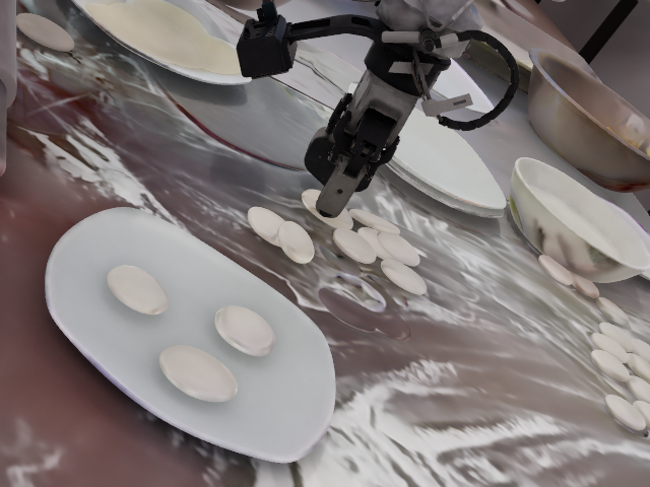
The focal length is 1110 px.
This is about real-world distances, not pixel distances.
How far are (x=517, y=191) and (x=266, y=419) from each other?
59.6 cm

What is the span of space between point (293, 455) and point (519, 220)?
621 millimetres

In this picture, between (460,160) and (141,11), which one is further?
(460,160)

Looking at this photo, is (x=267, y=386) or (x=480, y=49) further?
(x=480, y=49)

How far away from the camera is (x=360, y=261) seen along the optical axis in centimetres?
87.7

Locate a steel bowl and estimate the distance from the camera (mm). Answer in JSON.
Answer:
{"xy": [597, 151], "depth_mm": 1480}

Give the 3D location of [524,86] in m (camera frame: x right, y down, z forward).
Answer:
(0.309, -0.243, 1.725)

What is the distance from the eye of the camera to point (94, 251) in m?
0.653

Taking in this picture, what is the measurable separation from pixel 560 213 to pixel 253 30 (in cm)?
49.6

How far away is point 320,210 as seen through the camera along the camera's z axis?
2.919 feet

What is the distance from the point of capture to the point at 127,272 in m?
0.647

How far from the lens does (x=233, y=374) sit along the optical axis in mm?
648

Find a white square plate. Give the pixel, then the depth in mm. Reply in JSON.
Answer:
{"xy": [177, 69], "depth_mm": 926}

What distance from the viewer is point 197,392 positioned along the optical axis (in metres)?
0.597

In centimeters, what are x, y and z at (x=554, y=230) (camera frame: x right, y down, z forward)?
(23.0, -1.3, 111.8)

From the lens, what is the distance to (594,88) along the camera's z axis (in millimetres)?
1695

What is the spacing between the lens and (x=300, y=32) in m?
0.827

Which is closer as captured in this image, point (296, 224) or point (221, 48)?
point (296, 224)

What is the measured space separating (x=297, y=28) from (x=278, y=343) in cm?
27.2

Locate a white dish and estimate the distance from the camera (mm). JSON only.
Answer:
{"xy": [601, 259], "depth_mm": 1115}
